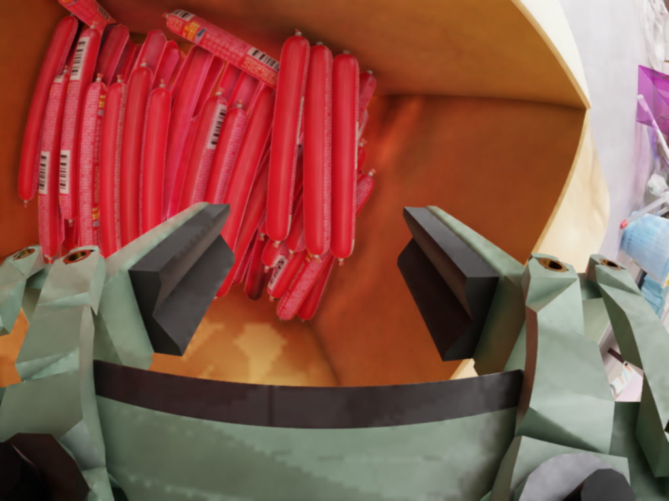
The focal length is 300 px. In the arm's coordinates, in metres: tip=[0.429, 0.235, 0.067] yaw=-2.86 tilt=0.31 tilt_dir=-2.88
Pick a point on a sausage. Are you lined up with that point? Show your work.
Sausage: pixel (48, 209)
Where the gripper would land: (274, 181)
Error right in the picture ~ -0.175 m
Error up in the picture ~ -0.004 m
Picture right, in the arm's axes = (cos(yaw), sin(yaw)) = (cos(-2.86), sin(-2.86)) = (-0.961, -0.278)
Picture up, in the arm's axes = (-sin(yaw), cos(yaw)) = (0.278, -0.961)
Move = error right * picture right + error up * picture up = -0.175 * (-0.961, -0.278) + (-0.004) * (0.278, -0.961) = (0.167, 0.052) m
New position = tip + move = (0.429, 0.235) + (0.167, 0.052) = (0.596, 0.287) m
Distance to move = sqrt(0.167**2 + 0.052**2) = 0.175 m
Lined up (within 0.02 m)? 0.175 >= 0.02, so no
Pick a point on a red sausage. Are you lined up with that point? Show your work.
Red sausage: pixel (312, 217)
Where the gripper would land: (274, 181)
Error right in the picture ~ 0.022 m
Error up in the picture ~ -0.022 m
Picture right, in the arm's axes = (cos(yaw), sin(yaw)) = (cos(-2.86), sin(-2.86)) = (-0.961, -0.278)
Picture up, in the arm's axes = (-sin(yaw), cos(yaw)) = (0.278, -0.961)
Move = error right * picture right + error up * picture up = 0.022 * (-0.961, -0.278) + (-0.022) * (0.278, -0.961) = (-0.027, 0.015) m
New position = tip + move = (0.429, 0.235) + (-0.027, 0.015) = (0.402, 0.250) m
Distance to move = sqrt((-0.027)**2 + 0.015**2) = 0.031 m
Lined up (within 0.02 m)? 0.031 >= 0.02, so no
